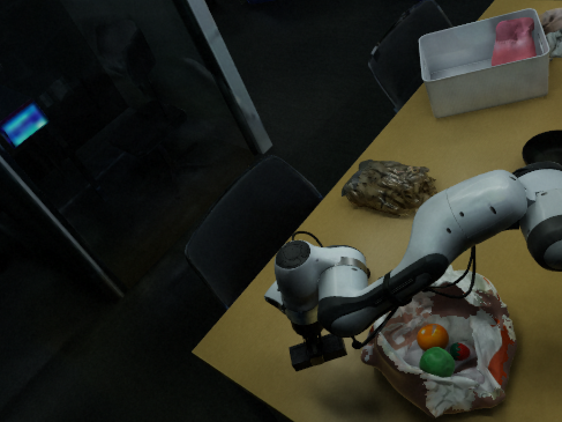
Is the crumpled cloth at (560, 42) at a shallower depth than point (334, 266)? No
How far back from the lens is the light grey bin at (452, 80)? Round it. 6 ft
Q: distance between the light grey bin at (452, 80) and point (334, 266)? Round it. 3 ft
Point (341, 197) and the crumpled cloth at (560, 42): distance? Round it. 3 ft
